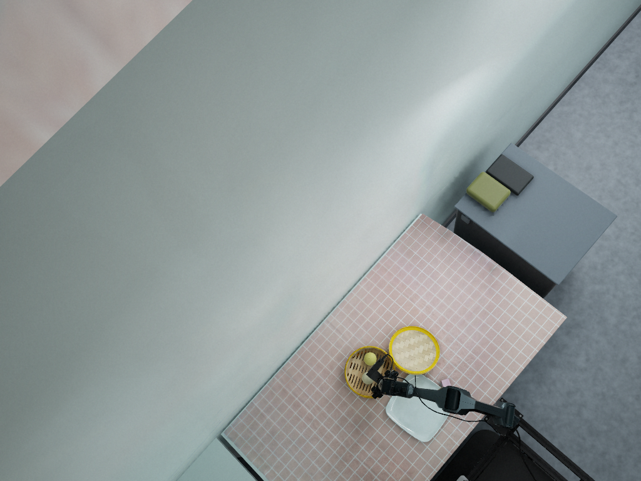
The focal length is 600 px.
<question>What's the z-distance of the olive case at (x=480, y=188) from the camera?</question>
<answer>9.2 ft</answer>
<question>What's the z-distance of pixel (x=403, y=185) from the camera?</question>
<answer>7.8 ft</answer>
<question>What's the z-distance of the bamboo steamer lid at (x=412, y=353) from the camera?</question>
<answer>8.7 ft</answer>
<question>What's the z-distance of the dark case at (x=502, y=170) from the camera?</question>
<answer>9.3 ft</answer>
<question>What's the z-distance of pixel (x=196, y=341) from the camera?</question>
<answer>5.9 ft</answer>
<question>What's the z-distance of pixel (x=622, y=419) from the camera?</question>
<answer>10.3 ft</answer>
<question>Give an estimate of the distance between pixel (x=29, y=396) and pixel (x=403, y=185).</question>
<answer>5.1 ft</answer>
